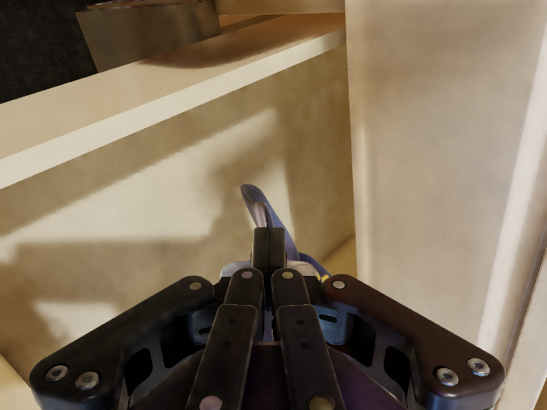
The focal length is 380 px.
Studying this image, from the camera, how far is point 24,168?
15.9cm

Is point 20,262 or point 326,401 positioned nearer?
point 326,401

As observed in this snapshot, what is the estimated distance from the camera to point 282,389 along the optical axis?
9.7 cm

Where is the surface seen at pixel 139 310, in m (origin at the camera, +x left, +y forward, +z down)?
(0.043, 0.122, 0.034)

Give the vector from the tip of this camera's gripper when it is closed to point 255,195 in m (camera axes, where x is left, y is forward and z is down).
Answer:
(0.012, 0.119, -0.027)

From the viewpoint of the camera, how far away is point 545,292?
0.222m

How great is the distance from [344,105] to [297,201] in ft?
0.429

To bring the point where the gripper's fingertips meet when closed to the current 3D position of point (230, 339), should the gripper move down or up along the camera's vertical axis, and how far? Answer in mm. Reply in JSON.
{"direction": "down", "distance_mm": 18}

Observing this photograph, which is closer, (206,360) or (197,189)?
(206,360)

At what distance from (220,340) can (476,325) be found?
0.772ft

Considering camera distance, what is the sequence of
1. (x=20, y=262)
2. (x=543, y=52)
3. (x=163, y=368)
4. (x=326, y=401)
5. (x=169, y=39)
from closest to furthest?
(x=326, y=401) → (x=163, y=368) → (x=543, y=52) → (x=20, y=262) → (x=169, y=39)

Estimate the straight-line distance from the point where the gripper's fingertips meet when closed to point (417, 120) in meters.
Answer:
0.118

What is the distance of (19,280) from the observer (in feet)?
0.875

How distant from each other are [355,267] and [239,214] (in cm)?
20.6

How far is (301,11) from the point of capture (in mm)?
271

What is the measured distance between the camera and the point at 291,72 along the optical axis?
1.275ft

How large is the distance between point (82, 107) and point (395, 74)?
173 mm

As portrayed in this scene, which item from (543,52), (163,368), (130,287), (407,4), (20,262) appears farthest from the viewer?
(130,287)

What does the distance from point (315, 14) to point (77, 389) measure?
0.343 m

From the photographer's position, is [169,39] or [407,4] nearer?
[407,4]

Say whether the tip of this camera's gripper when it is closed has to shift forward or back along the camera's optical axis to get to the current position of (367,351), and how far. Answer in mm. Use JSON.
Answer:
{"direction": "back", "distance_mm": 50}

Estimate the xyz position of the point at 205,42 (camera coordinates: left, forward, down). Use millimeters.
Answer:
(55, 310, -131)

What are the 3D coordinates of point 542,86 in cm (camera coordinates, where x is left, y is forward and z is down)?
(-12.3, 17.6, -5.4)

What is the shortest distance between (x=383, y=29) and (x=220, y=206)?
0.221 metres

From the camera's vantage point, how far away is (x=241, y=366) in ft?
0.316

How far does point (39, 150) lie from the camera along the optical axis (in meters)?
0.161

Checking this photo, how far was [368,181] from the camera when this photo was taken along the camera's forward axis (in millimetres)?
277
